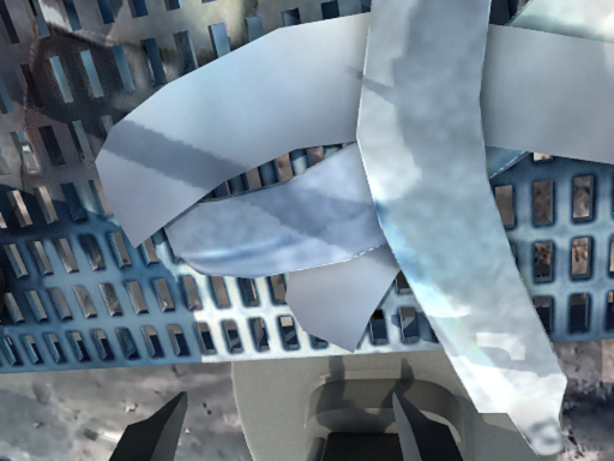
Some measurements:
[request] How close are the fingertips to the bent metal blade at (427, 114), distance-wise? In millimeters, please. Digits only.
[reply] 142
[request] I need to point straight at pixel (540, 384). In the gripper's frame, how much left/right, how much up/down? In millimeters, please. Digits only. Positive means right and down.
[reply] [152, 55]
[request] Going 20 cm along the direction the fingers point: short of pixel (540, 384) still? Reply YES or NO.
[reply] NO
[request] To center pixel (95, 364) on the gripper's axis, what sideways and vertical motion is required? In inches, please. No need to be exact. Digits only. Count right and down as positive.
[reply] [-6, 3]
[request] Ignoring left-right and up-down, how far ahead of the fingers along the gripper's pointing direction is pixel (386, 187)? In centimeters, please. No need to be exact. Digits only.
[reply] 8
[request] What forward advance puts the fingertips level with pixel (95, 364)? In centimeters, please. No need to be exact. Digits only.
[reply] 15
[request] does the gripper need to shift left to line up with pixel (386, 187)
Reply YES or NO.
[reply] NO
